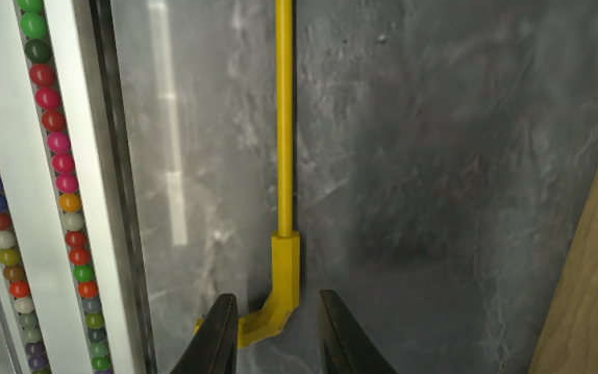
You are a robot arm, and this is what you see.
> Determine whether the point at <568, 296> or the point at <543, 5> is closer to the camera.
the point at <543, 5>
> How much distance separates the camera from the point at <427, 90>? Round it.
around 0.11 m
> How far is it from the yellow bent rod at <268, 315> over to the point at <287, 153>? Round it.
around 0.06 m
